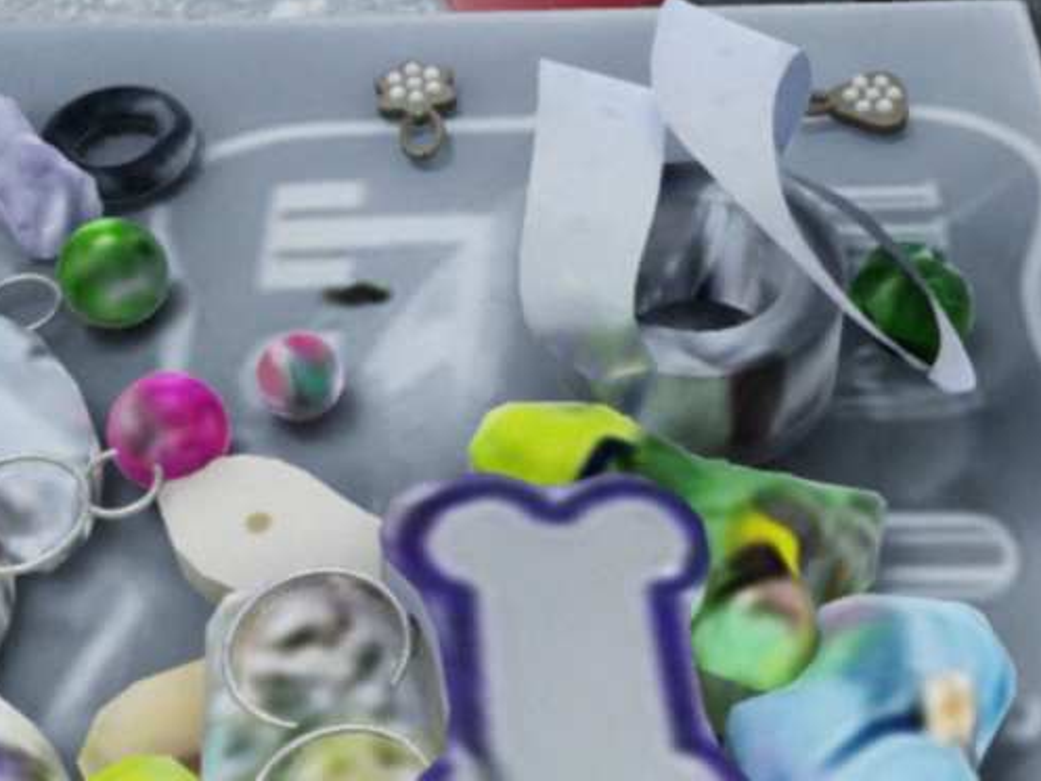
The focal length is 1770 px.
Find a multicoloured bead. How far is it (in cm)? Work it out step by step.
Pixel: (302, 375)
Edge pixels: (299, 332), (299, 420)
Apparent span = 420 - 332 = 88 px
Real span: about 1.2 cm
Distance from the camera = focal length * real span / apparent span = 1770 * 1.2 / 88 = 24.1 cm
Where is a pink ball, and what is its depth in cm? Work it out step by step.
Pixel: (158, 442)
Edge pixels: (117, 397), (171, 479)
Apparent span = sqrt((171 - 117)^2 + (479 - 397)^2) = 98 px
Real span: about 1.3 cm
Distance from the camera = focal length * real span / apparent span = 1770 * 1.3 / 98 = 23.5 cm
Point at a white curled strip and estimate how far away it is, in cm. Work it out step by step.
Pixel: (614, 191)
Edge pixels: (616, 79), (797, 442)
Apparent span = sqrt((797 - 616)^2 + (442 - 79)^2) = 406 px
Real span: about 5.4 cm
Distance from the camera = focal length * real span / apparent span = 1770 * 5.4 / 406 = 23.5 cm
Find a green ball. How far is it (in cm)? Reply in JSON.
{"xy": [114, 287], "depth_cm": 24.7}
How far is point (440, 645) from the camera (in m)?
0.187
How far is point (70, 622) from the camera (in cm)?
22.5
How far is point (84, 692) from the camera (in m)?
0.218
